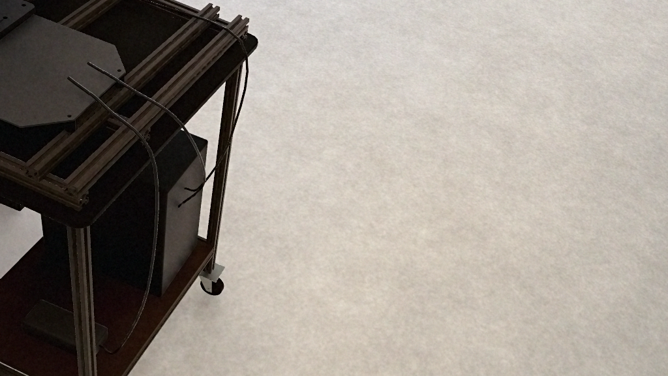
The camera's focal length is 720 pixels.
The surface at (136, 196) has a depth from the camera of one hundred twenty-four centimetres.
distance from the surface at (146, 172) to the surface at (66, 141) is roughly thirty-five centimetres
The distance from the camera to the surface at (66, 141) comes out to eighty-nine centimetres.
